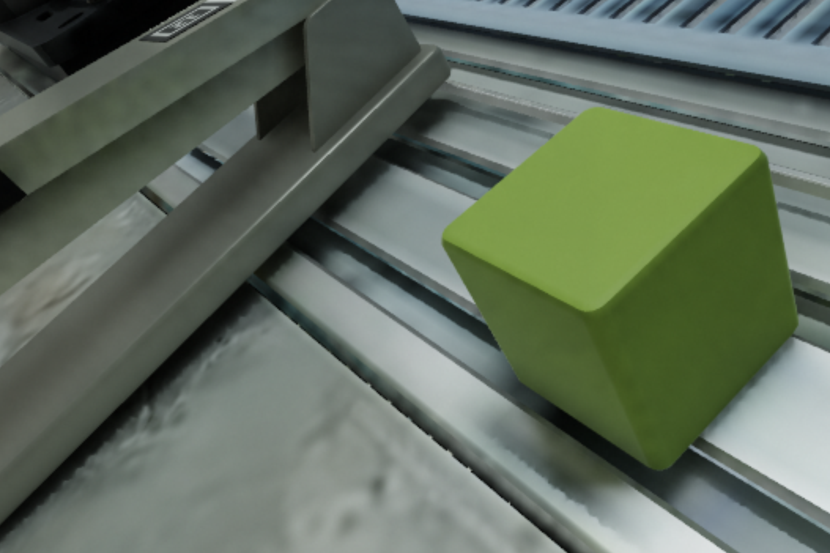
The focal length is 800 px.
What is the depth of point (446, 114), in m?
0.189
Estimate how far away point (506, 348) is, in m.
0.110
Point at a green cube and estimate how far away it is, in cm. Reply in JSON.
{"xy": [648, 308], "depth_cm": 8.4}
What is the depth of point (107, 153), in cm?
14.6
